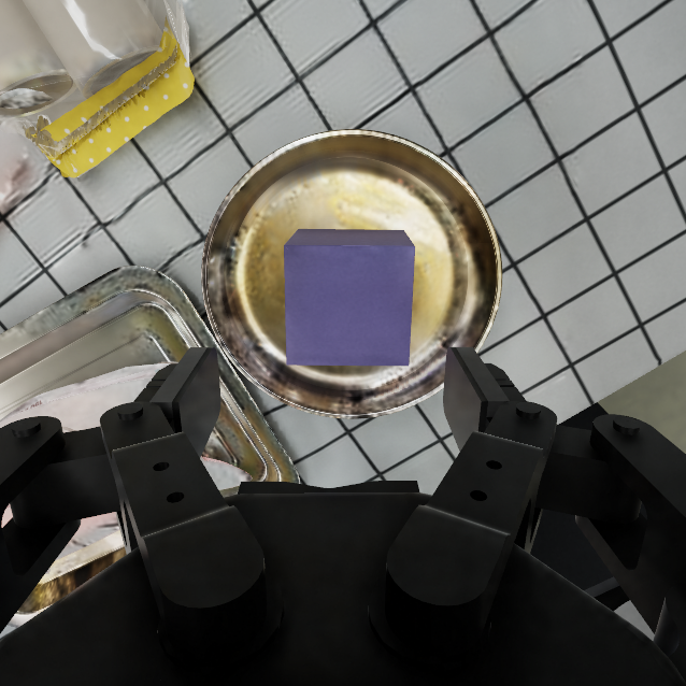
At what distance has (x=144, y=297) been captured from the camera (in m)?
0.316

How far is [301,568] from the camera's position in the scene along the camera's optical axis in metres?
0.072

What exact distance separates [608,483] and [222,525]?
3.08 inches

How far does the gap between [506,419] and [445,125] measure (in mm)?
227

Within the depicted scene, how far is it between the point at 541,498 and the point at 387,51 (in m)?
0.253

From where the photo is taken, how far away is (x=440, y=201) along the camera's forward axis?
0.243m

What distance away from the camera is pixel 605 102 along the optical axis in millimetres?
281

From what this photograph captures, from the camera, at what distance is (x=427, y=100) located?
0.931 feet

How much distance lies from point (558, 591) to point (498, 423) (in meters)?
0.042

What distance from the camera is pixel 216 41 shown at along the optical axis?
278 mm

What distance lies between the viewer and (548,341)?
1.072ft

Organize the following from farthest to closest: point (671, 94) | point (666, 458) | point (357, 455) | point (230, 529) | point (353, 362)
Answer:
point (357, 455) > point (671, 94) > point (353, 362) > point (666, 458) > point (230, 529)

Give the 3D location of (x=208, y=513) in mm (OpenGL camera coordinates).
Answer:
(-19, -24, -74)

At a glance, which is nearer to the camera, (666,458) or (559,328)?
(666,458)

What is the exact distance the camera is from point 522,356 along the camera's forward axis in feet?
1.085

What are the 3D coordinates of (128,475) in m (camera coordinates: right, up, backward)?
(-0.033, -0.021, -0.082)

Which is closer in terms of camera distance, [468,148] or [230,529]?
[230,529]
